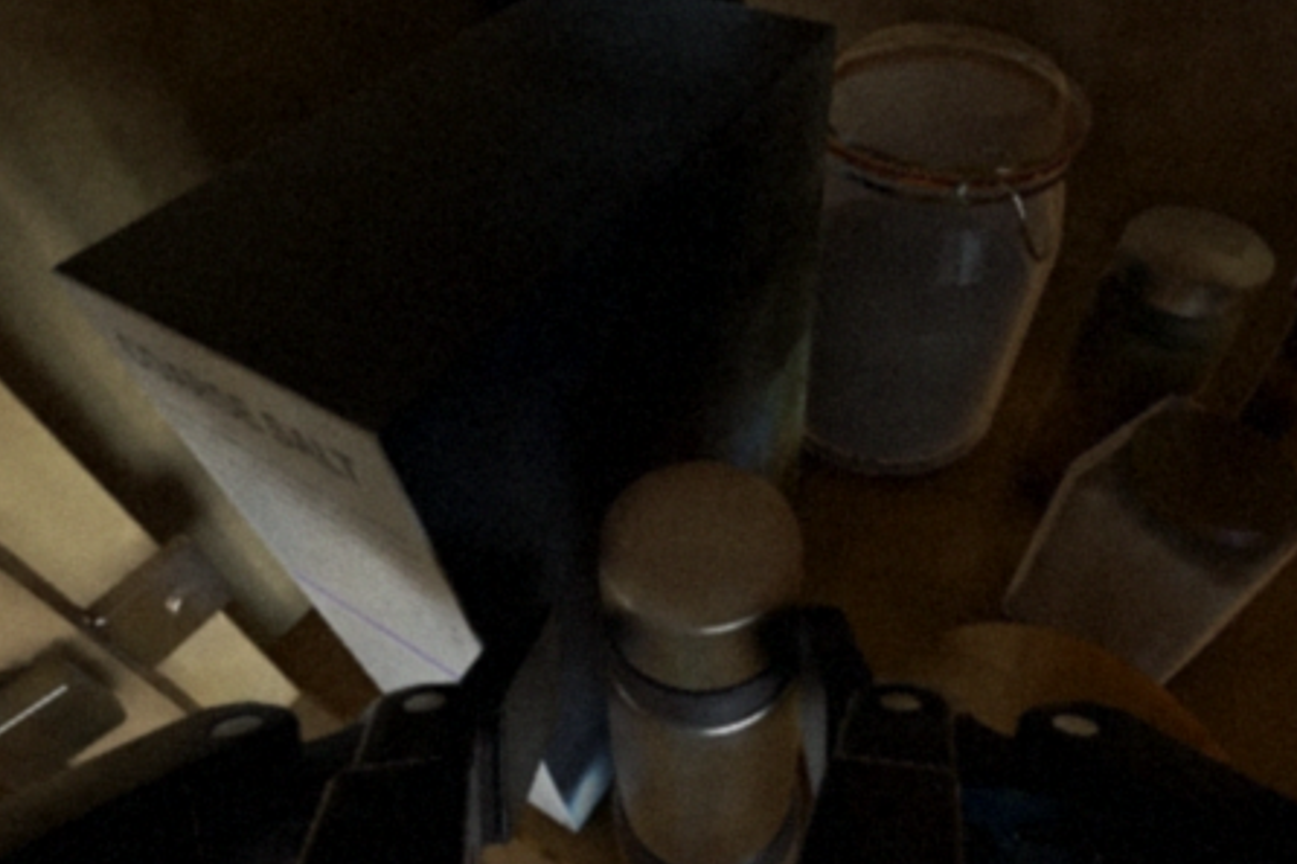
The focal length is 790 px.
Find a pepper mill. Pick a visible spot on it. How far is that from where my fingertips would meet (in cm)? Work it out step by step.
Where the fingertips would meet: pixel (679, 659), depth: about 14.1 cm
Pepper mill: pixel (661, 562), depth: about 11.3 cm
Forward = object depth - fingertip depth = 11.3 - 14.1 = -2.8 cm
Right of the fingertips: about -0.1 cm
Down from the fingertips: about -2.0 cm
Total distance = sqrt(forward^2 + right^2 + down^2) = sqrt((-2.8)^2 + (-0.1)^2 + (-2.0)^2) = 3.4 cm
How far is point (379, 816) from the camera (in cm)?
6.2
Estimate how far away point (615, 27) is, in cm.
17.0
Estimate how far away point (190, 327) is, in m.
0.110
